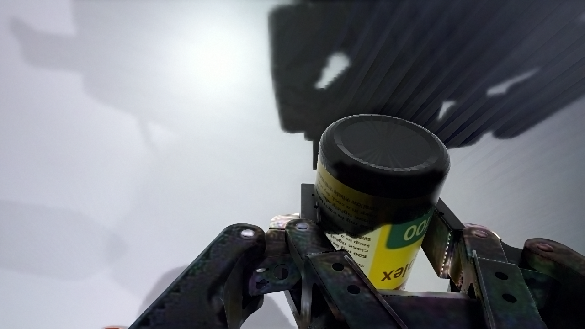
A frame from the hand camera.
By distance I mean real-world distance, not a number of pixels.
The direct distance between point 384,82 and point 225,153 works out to 3.4in.
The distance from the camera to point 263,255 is 4.5in.
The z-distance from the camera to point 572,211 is 8.2in.
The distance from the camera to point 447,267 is 5.3in.
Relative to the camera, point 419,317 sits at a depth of 3.4in.
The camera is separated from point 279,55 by 6.2in.
